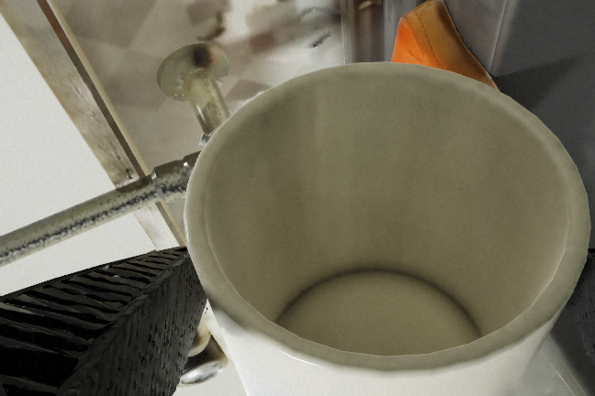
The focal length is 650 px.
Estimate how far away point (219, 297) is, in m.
0.110
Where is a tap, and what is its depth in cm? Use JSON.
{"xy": [151, 191], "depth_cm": 34.7}
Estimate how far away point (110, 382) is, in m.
0.090
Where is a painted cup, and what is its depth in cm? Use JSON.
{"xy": [361, 277], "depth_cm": 20.5}
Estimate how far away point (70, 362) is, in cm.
8.7
